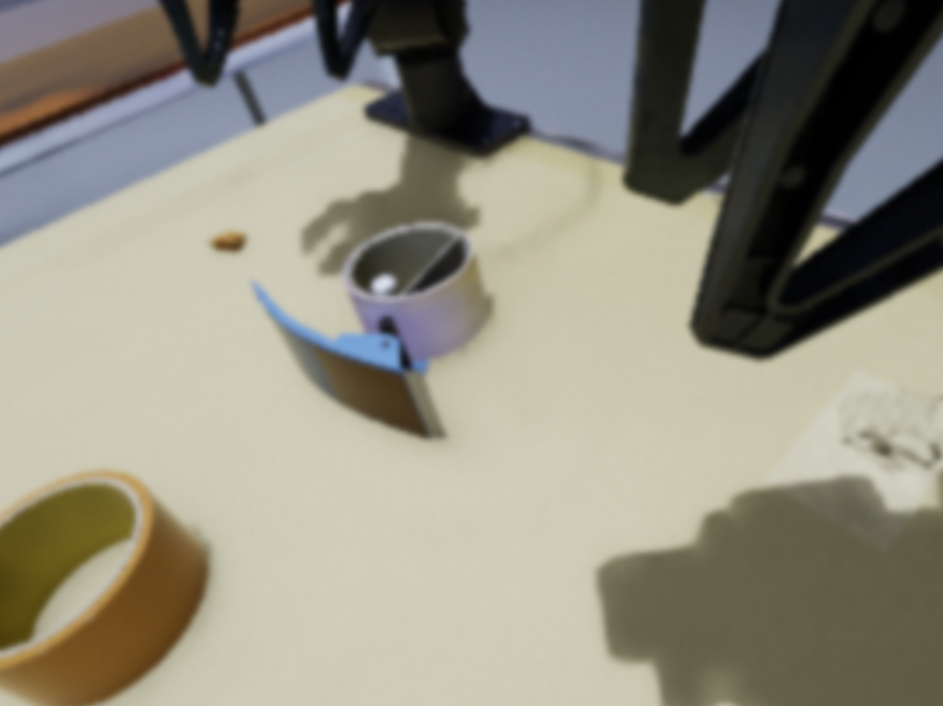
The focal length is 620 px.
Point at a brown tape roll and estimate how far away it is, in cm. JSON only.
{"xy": [116, 655], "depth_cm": 25.2}
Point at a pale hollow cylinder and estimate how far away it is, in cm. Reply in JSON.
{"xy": [447, 332], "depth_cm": 36.9}
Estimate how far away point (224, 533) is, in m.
0.314
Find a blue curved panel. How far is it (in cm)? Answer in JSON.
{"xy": [384, 366], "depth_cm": 30.2}
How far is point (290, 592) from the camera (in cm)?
28.4
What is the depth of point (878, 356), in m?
0.327
